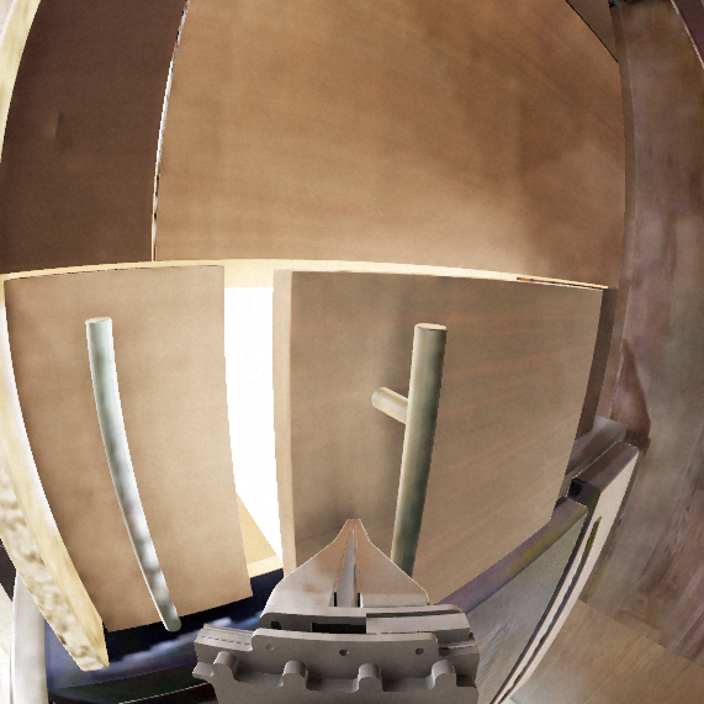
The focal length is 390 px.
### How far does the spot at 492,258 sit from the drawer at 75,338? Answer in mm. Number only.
314

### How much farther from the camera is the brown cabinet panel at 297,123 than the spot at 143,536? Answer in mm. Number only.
28

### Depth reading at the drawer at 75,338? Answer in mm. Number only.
161

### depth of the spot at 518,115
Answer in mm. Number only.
300

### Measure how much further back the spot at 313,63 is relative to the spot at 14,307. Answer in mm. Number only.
52

